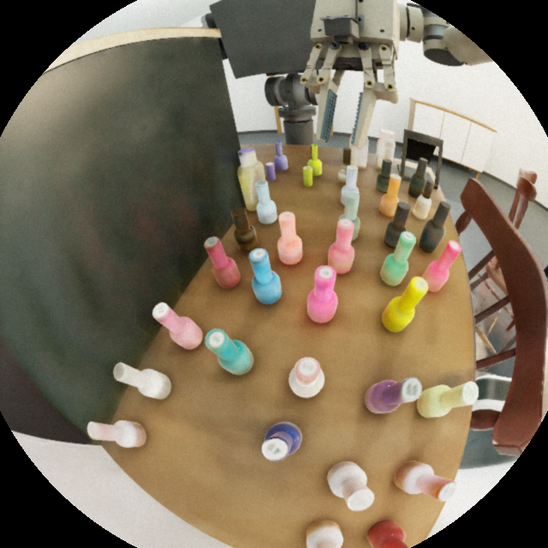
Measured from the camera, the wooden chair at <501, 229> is 20.0 centimetres away.
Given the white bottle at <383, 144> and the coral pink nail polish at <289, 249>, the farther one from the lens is the white bottle.
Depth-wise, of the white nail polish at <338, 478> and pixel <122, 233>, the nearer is the white nail polish at <338, 478>.
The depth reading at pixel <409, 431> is 12.9 centimetres.
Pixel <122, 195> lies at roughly 14.5 centimetres from the camera.
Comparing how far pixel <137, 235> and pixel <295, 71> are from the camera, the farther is pixel <295, 71>.
